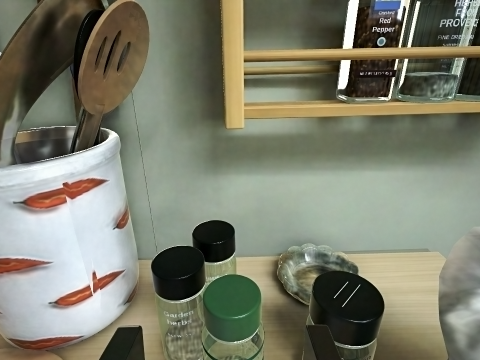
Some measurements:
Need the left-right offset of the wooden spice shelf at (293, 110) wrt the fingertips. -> right: 5.4cm
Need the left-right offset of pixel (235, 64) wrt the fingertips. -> right: 0.4cm
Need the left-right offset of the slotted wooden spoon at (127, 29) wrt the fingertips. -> left: 7.1cm
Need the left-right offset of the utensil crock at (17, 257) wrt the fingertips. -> left: 15.8cm
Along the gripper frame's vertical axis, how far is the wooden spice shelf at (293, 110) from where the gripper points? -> up: 7.7cm
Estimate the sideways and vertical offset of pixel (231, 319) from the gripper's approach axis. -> right: 0.2cm; down: 3.7cm
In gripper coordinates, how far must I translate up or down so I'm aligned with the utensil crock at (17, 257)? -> down: 2.9cm
